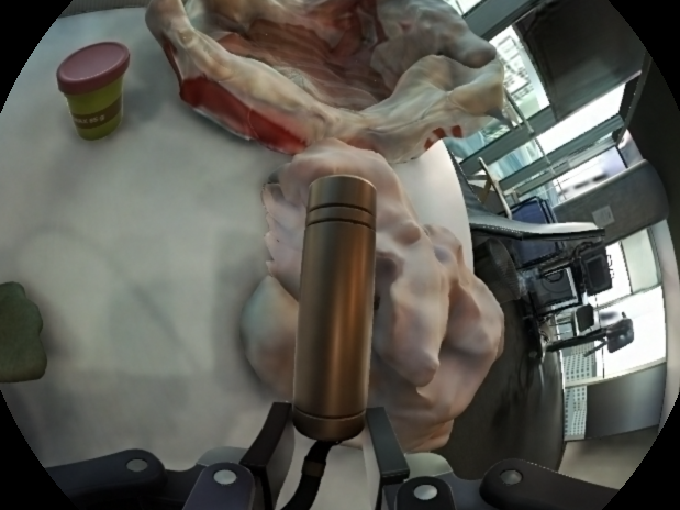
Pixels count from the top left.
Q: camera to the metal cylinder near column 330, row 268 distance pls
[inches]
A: 3.0 inches
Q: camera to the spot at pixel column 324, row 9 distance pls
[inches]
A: 8.8 inches
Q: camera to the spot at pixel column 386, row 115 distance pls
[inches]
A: 7.4 inches
